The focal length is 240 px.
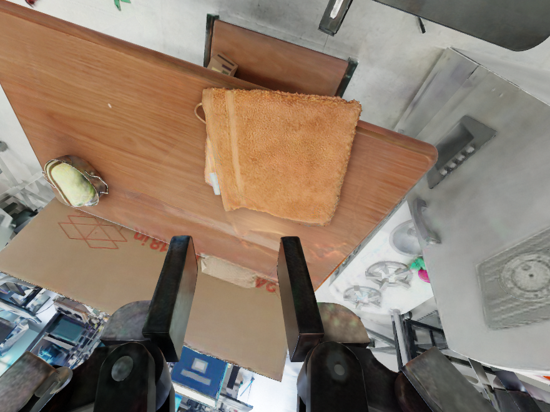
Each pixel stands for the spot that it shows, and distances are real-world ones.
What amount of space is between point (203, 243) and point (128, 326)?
426mm

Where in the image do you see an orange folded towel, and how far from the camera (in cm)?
(265, 166), 31.9 cm

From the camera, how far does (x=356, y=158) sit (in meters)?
0.302

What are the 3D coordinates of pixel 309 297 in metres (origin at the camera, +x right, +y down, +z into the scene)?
(0.009, 0.027, 0.071)

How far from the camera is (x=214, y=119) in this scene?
288 mm

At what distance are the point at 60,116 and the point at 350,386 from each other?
48.3 centimetres

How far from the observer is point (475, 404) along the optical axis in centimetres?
5.0

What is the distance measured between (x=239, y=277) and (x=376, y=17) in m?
0.869

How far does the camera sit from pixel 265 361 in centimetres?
41.8

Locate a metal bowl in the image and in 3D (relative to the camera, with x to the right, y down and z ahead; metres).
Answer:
(97, 186), at (-0.323, -0.034, 0.387)

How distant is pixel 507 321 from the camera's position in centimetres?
31.8

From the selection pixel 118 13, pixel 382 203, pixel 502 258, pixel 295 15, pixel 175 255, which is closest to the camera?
pixel 175 255

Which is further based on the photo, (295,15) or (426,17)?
(295,15)

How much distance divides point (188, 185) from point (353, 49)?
786 millimetres

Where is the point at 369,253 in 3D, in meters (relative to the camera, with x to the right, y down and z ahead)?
(0.285, 0.157, 0.817)

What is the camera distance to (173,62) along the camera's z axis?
0.266 meters

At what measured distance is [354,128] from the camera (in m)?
0.274

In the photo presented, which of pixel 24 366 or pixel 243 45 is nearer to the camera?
pixel 24 366

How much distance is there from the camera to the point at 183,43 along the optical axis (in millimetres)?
915
